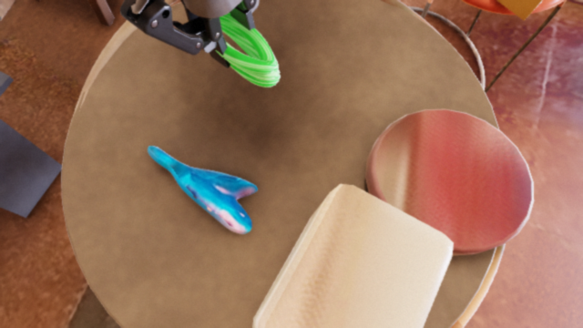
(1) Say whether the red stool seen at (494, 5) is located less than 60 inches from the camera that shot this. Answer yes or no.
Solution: yes
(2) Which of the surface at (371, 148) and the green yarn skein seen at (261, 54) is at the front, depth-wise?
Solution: the green yarn skein seen at (261, 54)
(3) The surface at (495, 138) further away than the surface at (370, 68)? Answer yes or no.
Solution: no
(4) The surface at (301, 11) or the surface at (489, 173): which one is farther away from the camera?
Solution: the surface at (301, 11)
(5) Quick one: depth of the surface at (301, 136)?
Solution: 18.8 inches
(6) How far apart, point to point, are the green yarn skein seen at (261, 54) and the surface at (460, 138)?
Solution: 8.3 inches
